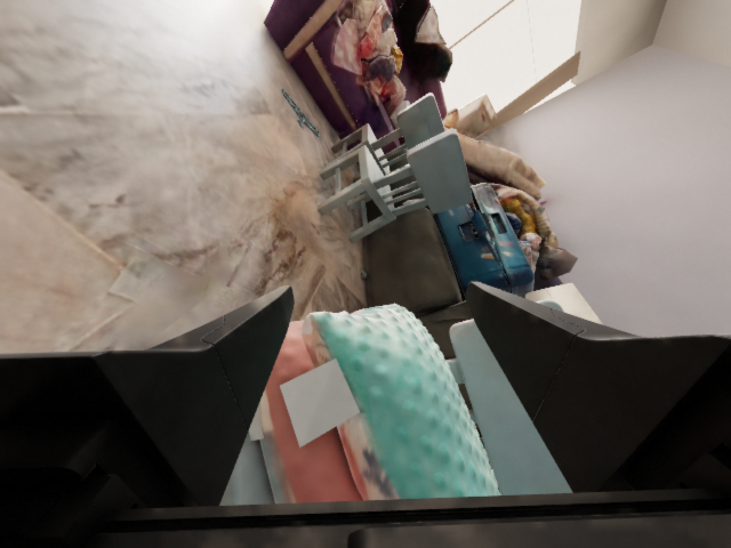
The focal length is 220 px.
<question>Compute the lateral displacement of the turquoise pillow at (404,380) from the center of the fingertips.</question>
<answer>Right by 3.0 cm.</answer>
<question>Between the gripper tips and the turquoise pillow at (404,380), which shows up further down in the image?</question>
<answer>The turquoise pillow at (404,380).</answer>
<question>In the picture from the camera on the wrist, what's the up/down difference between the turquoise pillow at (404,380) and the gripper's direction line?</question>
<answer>Down by 12.2 cm.</answer>
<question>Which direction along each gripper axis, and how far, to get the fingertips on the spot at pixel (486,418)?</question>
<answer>Right by 19.8 cm, down by 32.2 cm and forward by 13.3 cm.</answer>
